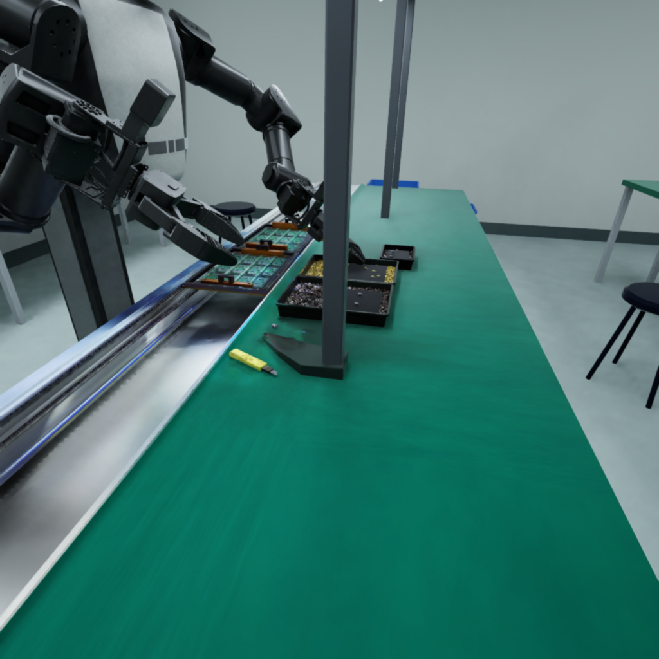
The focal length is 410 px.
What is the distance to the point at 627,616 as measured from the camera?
1.280 ft

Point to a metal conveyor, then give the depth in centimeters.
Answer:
(26, 414), 66.2 centimeters

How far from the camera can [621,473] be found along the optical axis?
1.518m

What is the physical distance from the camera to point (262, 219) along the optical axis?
1.743m

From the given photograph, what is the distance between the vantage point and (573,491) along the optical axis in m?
0.517

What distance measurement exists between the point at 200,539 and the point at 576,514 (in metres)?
0.433

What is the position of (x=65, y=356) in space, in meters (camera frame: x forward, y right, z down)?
(0.779, -0.497, 0.051)

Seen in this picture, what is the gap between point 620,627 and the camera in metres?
0.382

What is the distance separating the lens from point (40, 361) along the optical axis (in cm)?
210.7

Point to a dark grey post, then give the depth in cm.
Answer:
[340,82], 51.9 cm

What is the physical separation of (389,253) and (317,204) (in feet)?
0.983

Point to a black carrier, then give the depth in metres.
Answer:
[228, 285], 1.073 metres

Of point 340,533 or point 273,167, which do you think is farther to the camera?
point 273,167

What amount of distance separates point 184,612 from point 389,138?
64.62 inches

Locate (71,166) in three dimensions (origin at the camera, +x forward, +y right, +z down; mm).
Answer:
(527, -329, -207)

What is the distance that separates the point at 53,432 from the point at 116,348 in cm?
20.8

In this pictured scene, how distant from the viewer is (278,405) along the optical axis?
0.656m

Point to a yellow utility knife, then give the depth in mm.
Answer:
[232, 353], 770 mm

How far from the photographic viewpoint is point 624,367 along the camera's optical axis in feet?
7.066

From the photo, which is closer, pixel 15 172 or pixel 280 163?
pixel 15 172

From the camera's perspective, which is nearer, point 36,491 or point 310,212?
point 36,491
